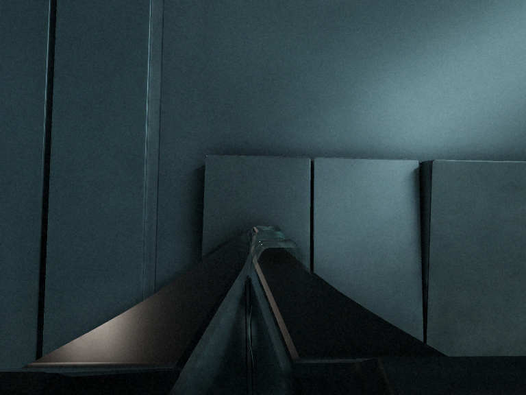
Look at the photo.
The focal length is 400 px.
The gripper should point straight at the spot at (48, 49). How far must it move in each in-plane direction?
54mm to the left and 46mm up
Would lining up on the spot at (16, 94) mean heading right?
no
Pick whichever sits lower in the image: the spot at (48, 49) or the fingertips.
the fingertips
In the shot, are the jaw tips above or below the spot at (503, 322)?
above
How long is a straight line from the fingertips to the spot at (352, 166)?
34mm
